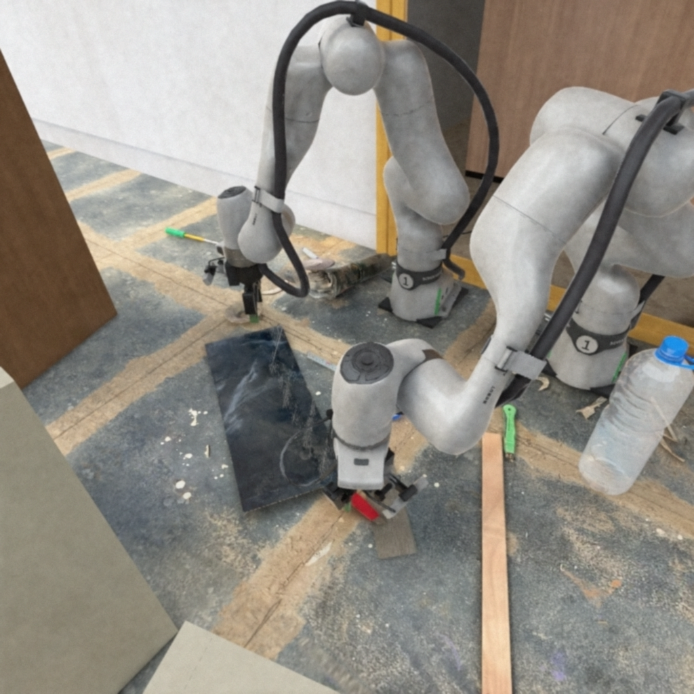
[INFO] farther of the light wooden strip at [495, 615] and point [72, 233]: point [72, 233]
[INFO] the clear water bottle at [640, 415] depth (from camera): 715 millimeters
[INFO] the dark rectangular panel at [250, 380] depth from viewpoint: 1115 millimeters
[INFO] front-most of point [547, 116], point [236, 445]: point [547, 116]
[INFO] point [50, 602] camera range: 500 millimeters
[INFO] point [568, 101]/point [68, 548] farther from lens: point [568, 101]
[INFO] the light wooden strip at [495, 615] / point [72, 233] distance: 1202 millimeters
